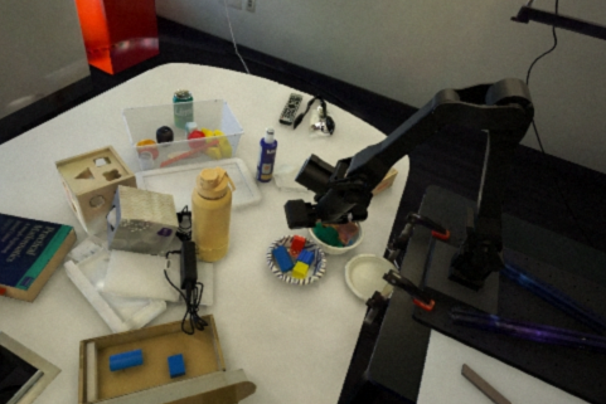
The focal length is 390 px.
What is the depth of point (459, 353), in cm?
73.0
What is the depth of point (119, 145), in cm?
124.1
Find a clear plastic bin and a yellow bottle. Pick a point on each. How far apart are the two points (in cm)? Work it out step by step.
Clear plastic bin: at (158, 154), depth ~ 112.3 cm
Yellow bottle: at (216, 227), depth ~ 89.0 cm
Gap across the image ~ 28.1 cm
Depth gap = 112.3 - 89.0 = 23.3 cm
Total distance = sqrt(gap across the image**2 + depth gap**2) = sqrt(28.1**2 + 23.3**2) = 36.5 cm
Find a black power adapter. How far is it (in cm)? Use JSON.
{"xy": [189, 273], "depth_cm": 86.9}
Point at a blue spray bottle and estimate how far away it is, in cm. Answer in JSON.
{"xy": [265, 160], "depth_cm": 114.4}
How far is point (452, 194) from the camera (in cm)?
106.0
